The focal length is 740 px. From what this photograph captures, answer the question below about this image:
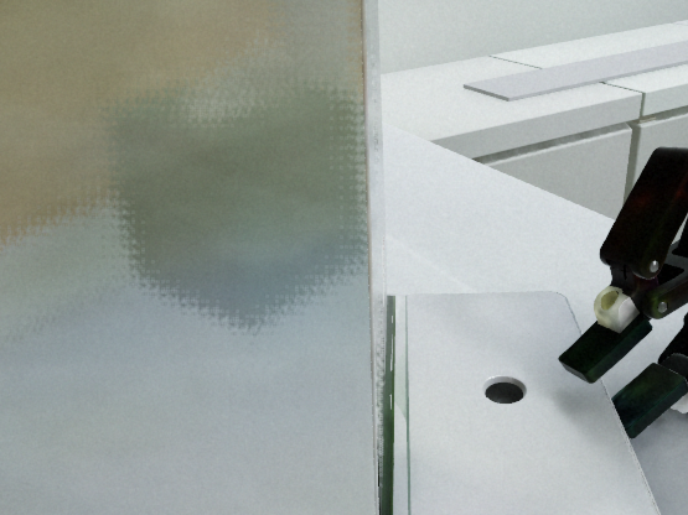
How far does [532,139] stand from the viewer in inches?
50.41

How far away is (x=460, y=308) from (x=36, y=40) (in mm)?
270

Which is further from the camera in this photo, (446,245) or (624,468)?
(446,245)

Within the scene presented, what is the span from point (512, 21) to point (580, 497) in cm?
160.4

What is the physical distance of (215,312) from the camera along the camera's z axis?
0.740ft

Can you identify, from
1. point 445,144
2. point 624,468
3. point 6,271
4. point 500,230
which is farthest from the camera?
point 445,144

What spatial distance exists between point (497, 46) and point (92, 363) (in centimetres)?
163.9

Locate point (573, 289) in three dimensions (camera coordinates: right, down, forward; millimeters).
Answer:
(143, 20, 467)

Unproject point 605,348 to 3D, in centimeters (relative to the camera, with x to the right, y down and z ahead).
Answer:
(11.2, 3.9, 32.3)

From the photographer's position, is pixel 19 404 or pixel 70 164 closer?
pixel 70 164

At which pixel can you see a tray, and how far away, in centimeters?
[397,384], 34.5 centimeters

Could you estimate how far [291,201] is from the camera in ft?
0.681

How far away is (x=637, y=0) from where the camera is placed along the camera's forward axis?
6.181ft

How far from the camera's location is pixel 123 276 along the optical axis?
222 millimetres

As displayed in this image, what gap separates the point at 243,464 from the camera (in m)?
0.253

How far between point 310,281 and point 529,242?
1.123ft

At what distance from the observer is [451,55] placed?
167.6 cm

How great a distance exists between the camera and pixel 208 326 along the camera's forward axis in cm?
22.8
